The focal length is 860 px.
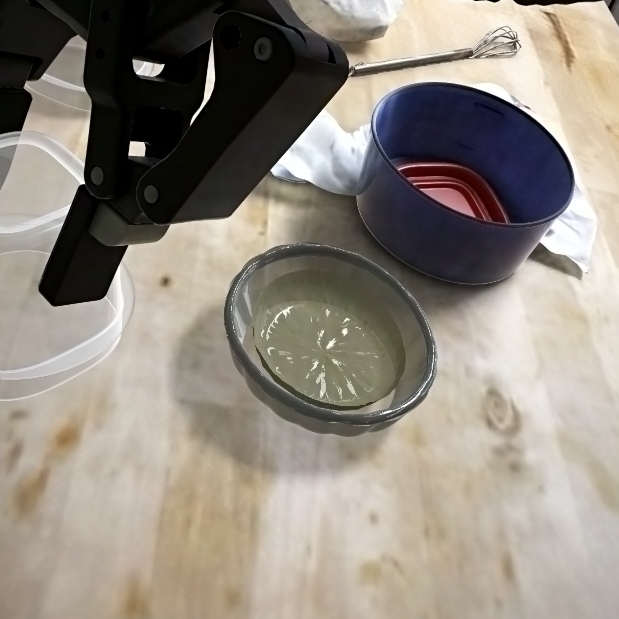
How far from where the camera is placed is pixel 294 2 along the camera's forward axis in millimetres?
556

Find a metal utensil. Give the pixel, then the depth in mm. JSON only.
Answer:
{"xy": [372, 66], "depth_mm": 566}

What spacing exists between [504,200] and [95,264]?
0.299 meters

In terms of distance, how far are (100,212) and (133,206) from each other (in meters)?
0.012

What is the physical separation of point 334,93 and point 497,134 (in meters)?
0.286

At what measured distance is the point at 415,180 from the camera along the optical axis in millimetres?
468

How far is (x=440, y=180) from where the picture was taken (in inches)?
18.60

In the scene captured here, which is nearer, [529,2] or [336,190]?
[529,2]

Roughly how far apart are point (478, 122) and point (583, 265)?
97 millimetres

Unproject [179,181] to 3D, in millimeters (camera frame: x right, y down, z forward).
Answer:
(-31, -31, 208)

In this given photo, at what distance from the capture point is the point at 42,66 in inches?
10.36

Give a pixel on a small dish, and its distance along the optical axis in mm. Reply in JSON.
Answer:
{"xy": [360, 312], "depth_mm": 390}

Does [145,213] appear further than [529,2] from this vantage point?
No

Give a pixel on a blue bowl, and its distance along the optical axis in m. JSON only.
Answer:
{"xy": [459, 114], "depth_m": 0.476}

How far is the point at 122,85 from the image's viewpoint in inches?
8.39

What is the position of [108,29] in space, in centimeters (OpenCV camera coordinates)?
(-4.9, -6.8, 20.9)

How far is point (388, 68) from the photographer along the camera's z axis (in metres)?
0.574

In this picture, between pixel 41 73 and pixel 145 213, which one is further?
pixel 41 73

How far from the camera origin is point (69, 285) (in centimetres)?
24.4

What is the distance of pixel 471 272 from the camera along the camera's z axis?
426 millimetres
